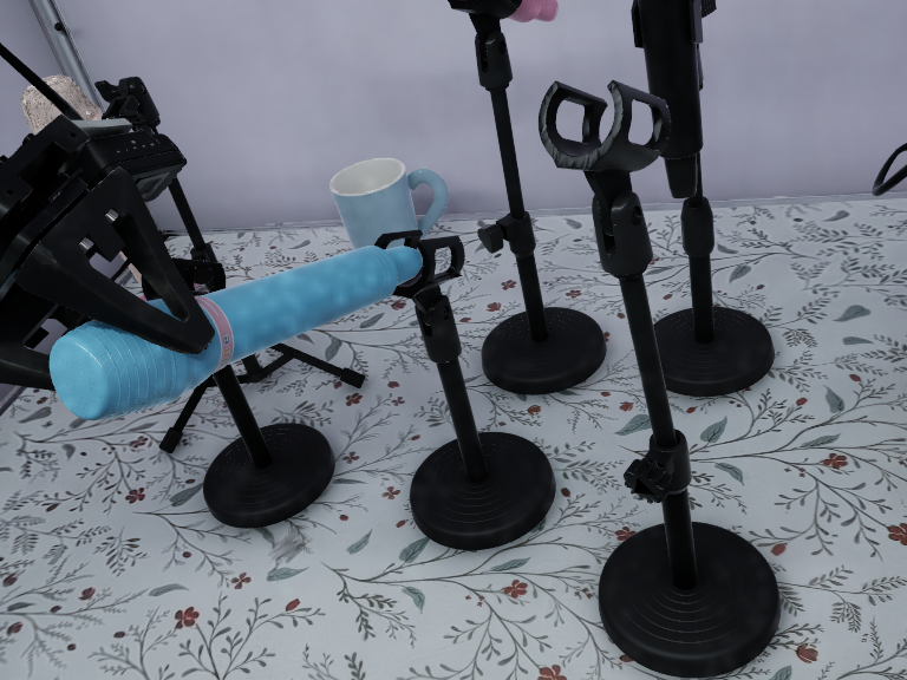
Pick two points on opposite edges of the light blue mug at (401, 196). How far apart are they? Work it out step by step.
True size ~ 12.0 cm
Opposite edges: (337, 208), (447, 189)
Size in the image = sqrt((447 - 337)**2 + (208 - 189)**2) = 112 px
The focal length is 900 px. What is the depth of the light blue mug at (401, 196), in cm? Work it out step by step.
Depth = focal length * true size / size in the image = 900 * 12.0 / 112 = 96.4 cm
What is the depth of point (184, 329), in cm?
37.5
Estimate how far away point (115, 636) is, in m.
0.67
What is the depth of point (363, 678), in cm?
59.6
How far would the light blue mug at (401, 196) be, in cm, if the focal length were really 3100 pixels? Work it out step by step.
Depth = focal length * true size / size in the image = 3100 * 12.0 / 112 = 332.1 cm
